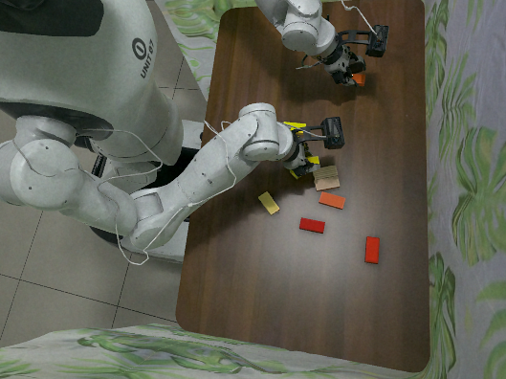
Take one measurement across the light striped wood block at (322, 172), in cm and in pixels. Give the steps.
Physical span ≈ 6.1 cm
Opposite edges: (312, 175), (336, 170)
Span in pixels = sqrt((336 - 312)^2 + (175 - 170)^2) = 25 px
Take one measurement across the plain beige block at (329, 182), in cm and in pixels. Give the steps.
Physical span ≈ 6.0 cm
Opposite edges: (314, 186), (338, 181)
Span in pixels = sqrt((338 - 314)^2 + (186 - 181)^2) = 25 px
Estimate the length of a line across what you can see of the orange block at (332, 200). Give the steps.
Physical span ≈ 6.0 cm
Opposite edges: (320, 197), (344, 203)
Span in pixels = sqrt((344 - 320)^2 + (203 - 197)^2) = 25 px
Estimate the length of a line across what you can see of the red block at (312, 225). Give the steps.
Physical span ≈ 5.9 cm
Opposite edges: (300, 223), (324, 228)
Span in pixels = sqrt((324 - 300)^2 + (228 - 223)^2) = 25 px
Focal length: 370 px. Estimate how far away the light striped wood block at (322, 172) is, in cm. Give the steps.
Distance from the camera = focal length * physical span / span in pixels = 370 * 6.1 / 25 = 90.3 cm
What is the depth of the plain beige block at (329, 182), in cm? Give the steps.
Distance from the camera = focal length * physical span / span in pixels = 370 * 6.0 / 25 = 88.8 cm
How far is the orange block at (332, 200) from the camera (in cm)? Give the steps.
Distance from the camera = focal length * physical span / span in pixels = 370 * 6.0 / 25 = 88.8 cm
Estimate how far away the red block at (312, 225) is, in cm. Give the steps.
Distance from the camera = focal length * physical span / span in pixels = 370 * 5.9 / 25 = 87.3 cm
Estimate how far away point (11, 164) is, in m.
0.558
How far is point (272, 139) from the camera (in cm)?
71.1
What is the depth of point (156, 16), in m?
2.260
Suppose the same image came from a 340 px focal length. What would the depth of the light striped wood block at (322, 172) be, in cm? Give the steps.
Distance from the camera = focal length * physical span / span in pixels = 340 * 6.1 / 25 = 83.0 cm
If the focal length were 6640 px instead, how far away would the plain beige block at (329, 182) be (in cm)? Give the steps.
Distance from the camera = focal length * physical span / span in pixels = 6640 * 6.0 / 25 = 1593.6 cm
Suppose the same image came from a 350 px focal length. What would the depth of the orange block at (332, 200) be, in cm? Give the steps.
Distance from the camera = focal length * physical span / span in pixels = 350 * 6.0 / 25 = 84.0 cm
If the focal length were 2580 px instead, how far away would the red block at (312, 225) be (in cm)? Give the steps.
Distance from the camera = focal length * physical span / span in pixels = 2580 * 5.9 / 25 = 608.9 cm
